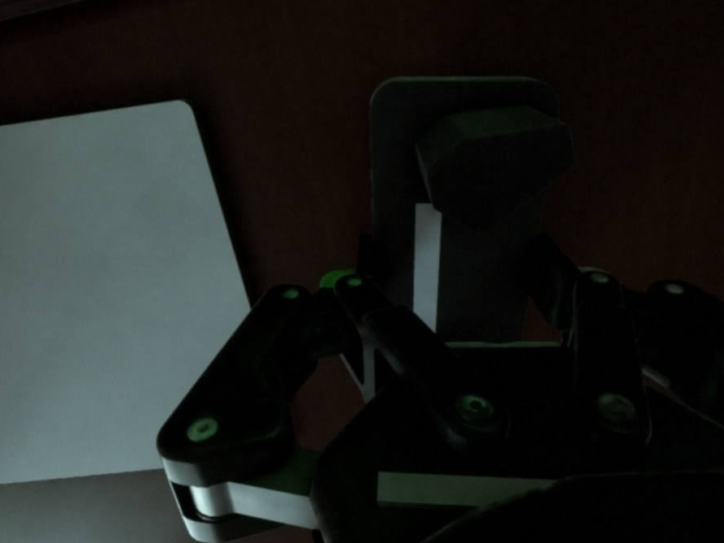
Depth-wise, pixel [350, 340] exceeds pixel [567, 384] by 0.039 m.
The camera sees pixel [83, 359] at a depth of 0.221 m.
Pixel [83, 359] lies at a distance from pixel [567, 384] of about 0.232 m.
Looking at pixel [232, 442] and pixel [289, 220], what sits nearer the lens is pixel [232, 442].
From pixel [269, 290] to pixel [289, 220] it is 0.078 m.
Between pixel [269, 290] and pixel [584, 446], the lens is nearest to pixel [584, 446].
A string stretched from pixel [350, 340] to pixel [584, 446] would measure 0.069 m.
